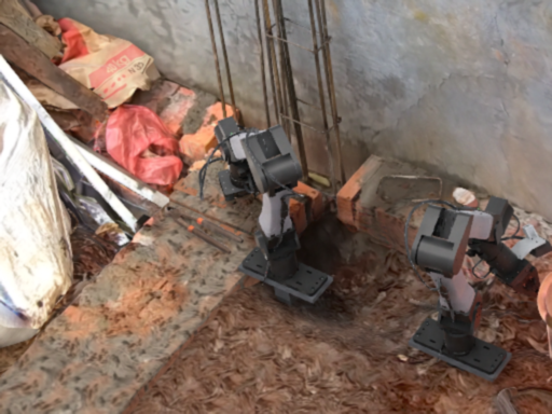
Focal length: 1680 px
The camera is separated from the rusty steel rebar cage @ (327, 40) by 3.86m.
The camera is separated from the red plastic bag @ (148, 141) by 4.21m.
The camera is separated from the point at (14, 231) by 3.84m.
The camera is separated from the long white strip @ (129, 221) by 4.13m.
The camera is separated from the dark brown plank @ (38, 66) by 4.23m.
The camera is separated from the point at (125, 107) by 4.27m.
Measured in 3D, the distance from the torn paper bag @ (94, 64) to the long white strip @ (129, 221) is 0.45m.
